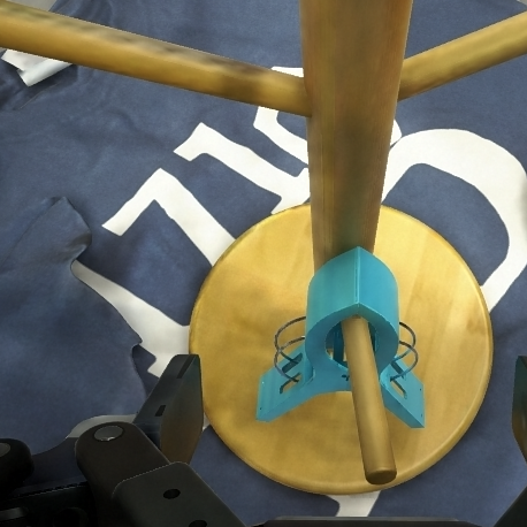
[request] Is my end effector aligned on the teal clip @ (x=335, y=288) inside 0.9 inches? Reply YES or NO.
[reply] YES.
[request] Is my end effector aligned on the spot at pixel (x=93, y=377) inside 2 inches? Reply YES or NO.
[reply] NO.
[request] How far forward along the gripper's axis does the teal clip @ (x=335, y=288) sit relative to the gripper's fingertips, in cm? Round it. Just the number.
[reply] 4
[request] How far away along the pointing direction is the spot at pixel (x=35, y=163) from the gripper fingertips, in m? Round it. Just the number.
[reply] 0.24
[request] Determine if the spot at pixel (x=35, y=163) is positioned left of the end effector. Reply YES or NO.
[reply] YES.
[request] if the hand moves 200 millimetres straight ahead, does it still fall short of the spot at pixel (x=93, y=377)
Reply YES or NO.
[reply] NO.
